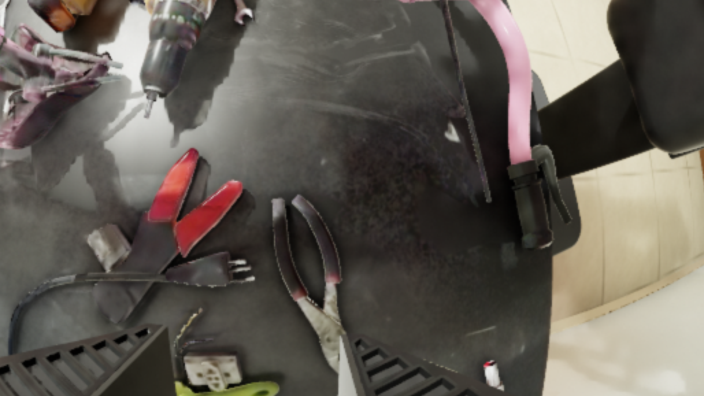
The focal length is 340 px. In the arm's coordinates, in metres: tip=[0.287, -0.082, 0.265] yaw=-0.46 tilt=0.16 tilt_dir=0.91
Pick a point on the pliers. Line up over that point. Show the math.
Pliers: pixel (330, 332)
Spot straight below the gripper: (283, 275)
Gap right in the image ≈ 0.040 m
Gap up in the image ≈ -0.051 m
Image right, in the arm's axes = (cos(yaw), sin(yaw)) = (cos(-0.46), sin(-0.46)) = (0.896, -0.444)
Image up, in the arm's axes = (-sin(yaw), cos(yaw)) = (0.444, 0.896)
Move = gap right × image right + gap up × image up = 0.040 × (0.896, -0.444) + (-0.051) × (0.444, 0.896) = (0.013, -0.063) m
Target = tip + move = (0.287, -0.082) + (0.013, -0.063) = (0.300, -0.145) m
Distance to move = √(0.013² + (-0.063)²) = 0.064 m
Lined up before the move (within 0.02 m)? 0.064 ≥ 0.02, so no
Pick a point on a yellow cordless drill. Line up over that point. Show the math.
Yellow cordless drill: pixel (178, 14)
Spot straight below the gripper: (283, 275)
Gap right in the image ≈ -0.097 m
Gap up in the image ≈ 0.223 m
Image right, in the arm's axes = (cos(yaw), sin(yaw)) = (cos(-0.46), sin(-0.46)) = (0.896, -0.444)
Image up, in the arm's axes = (-sin(yaw), cos(yaw)) = (0.444, 0.896)
Move = gap right × image right + gap up × image up = -0.097 × (0.896, -0.444) + 0.223 × (0.444, 0.896) = (0.012, 0.243) m
Target = tip + move = (0.287, -0.082) + (0.012, 0.243) = (0.299, 0.161) m
Distance to move = √(0.012² + 0.243²) = 0.243 m
Lined up before the move (within 0.02 m)? 0.243 ≥ 0.02, so no
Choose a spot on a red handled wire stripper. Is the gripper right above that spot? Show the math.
Red handled wire stripper: pixel (163, 236)
Spot straight below the gripper: (283, 275)
Gap right in the image ≈ -0.104 m
Gap up in the image ≈ 0.030 m
Image right, in the arm's axes = (cos(yaw), sin(yaw)) = (cos(-0.46), sin(-0.46)) = (0.896, -0.444)
Image up, in the arm's axes = (-sin(yaw), cos(yaw)) = (0.444, 0.896)
Move = gap right × image right + gap up × image up = -0.104 × (0.896, -0.444) + 0.030 × (0.444, 0.896) = (-0.080, 0.073) m
Target = tip + move = (0.287, -0.082) + (-0.080, 0.073) = (0.207, -0.009) m
Distance to move = √((-0.080)² + 0.073²) = 0.108 m
Lined up (within 0.02 m)? 0.108 ≥ 0.02, so no
